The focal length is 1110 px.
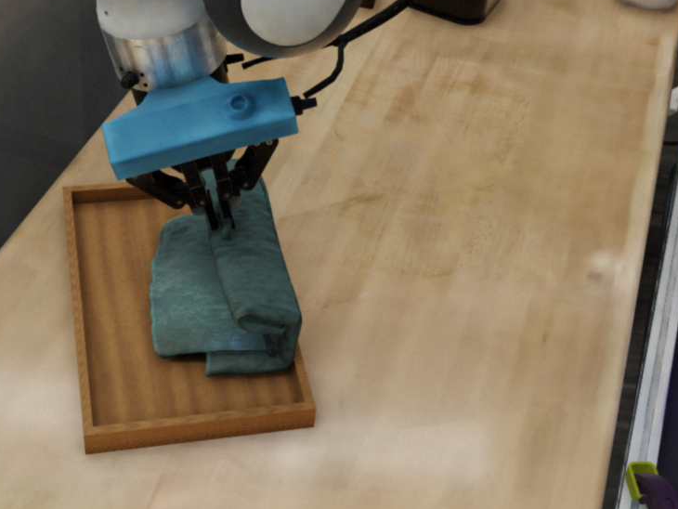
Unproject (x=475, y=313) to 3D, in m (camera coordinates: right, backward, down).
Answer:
(0.130, -1.059, 0.056)

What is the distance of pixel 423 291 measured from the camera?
42.30 inches

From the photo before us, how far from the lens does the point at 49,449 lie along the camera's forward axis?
89.7 centimetres

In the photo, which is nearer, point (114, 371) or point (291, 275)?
point (114, 371)

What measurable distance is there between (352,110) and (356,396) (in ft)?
1.387

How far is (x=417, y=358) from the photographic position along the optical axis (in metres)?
1.010

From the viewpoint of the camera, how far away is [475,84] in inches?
52.92

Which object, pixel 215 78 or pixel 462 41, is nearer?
pixel 215 78

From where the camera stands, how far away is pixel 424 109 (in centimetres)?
129.6

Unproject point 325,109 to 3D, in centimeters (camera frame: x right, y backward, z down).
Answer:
(-1.5, -127.7, -16.6)

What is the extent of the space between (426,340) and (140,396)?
0.879ft

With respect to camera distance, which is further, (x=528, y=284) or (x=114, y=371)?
(x=528, y=284)

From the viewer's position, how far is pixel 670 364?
105.9 cm

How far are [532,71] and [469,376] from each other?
52.0 centimetres

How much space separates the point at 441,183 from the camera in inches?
47.19

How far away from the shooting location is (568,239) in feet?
3.779

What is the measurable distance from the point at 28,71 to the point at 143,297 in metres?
0.451
